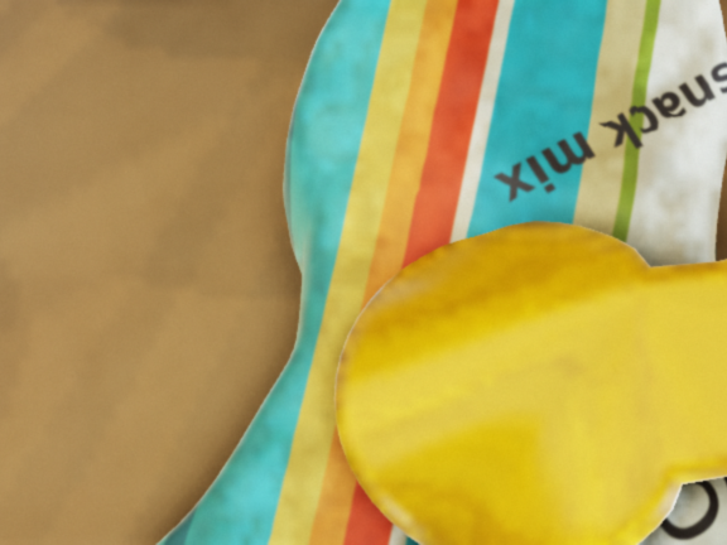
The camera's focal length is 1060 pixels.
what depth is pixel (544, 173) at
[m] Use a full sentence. The camera is separated from pixel (544, 173) by 0.096 m.
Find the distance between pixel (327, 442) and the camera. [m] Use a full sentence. Measured from the camera, pixel (327, 442) is 0.093 m away.
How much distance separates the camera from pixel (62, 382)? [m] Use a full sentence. In this image, the depth of pixel (62, 382) is roughly 0.120 m.
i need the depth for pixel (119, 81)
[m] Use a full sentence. From where the picture was taken, pixel (119, 81) is about 0.149 m away.
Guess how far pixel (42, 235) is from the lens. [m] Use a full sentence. From where the picture was taken, pixel (42, 235) is about 0.133 m away.
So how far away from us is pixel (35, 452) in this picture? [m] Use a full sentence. The distance from the camera to pixel (35, 452) is 0.116 m.
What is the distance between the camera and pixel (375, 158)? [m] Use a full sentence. The z-distance from the camera to pixel (375, 158) is 0.099 m.
